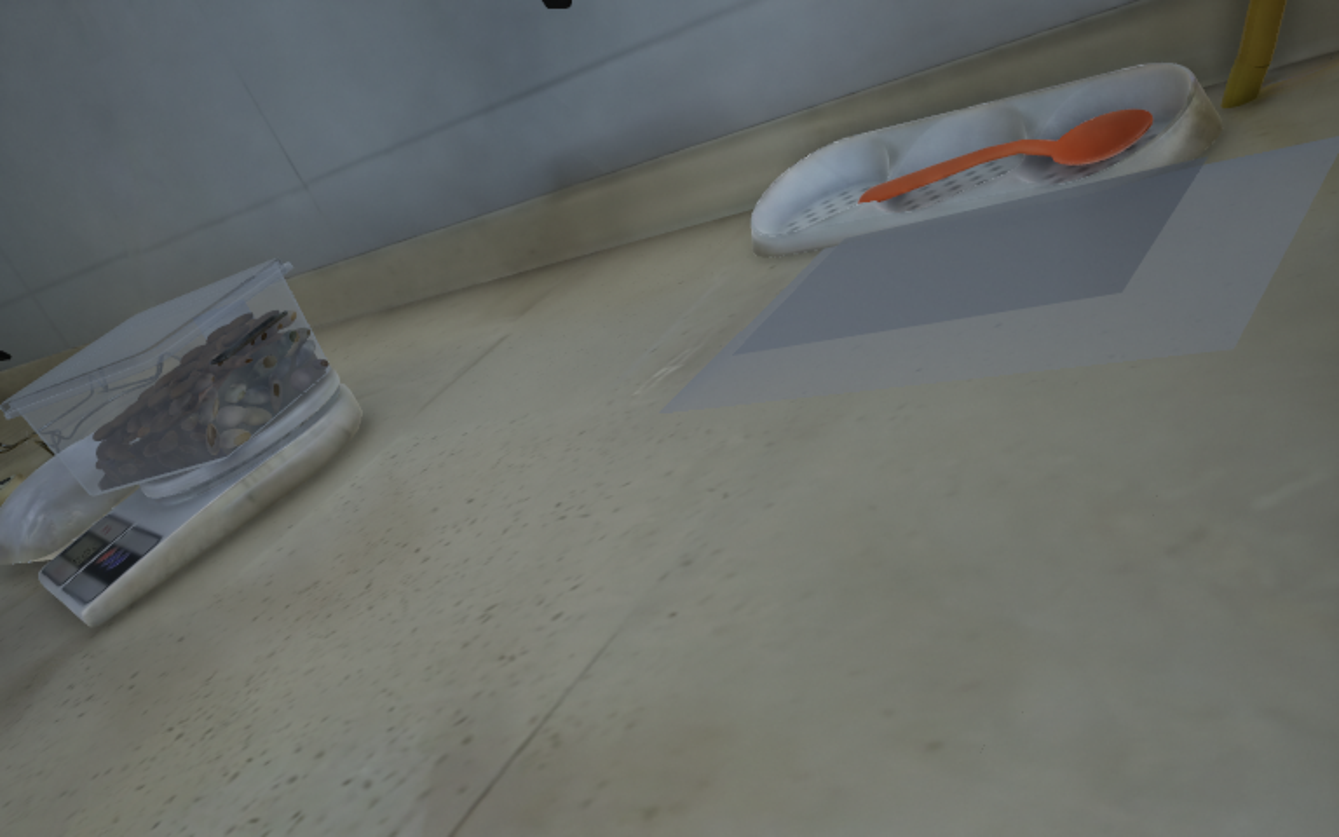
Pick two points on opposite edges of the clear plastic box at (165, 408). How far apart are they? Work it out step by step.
Real span ≈ 17.7 cm
Opposite edges: (64, 463), (311, 331)
Span in pixels = √((311 − 64)² + (463 − 331)²) = 280 px
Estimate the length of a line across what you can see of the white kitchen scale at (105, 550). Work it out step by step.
Real span ≈ 21.1 cm
Opposite edges: (57, 599), (351, 392)
Span in pixels = √((351 − 57)² + (599 − 392)²) = 360 px
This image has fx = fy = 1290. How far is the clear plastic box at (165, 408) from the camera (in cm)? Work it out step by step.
Distance from the camera = focal length × real span / span in pixels = 1290 × 17.7 / 280 = 81.5 cm
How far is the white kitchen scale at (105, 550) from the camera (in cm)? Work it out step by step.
Distance from the camera = focal length × real span / span in pixels = 1290 × 21.1 / 360 = 75.6 cm
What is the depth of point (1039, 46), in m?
0.705
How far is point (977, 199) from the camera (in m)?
0.640
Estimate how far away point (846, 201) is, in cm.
77.1
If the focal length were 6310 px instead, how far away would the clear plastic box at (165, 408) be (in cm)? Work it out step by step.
Distance from the camera = focal length × real span / span in pixels = 6310 × 17.7 / 280 = 398.9 cm
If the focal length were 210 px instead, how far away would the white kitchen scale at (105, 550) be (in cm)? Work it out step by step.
Distance from the camera = focal length × real span / span in pixels = 210 × 21.1 / 360 = 12.3 cm
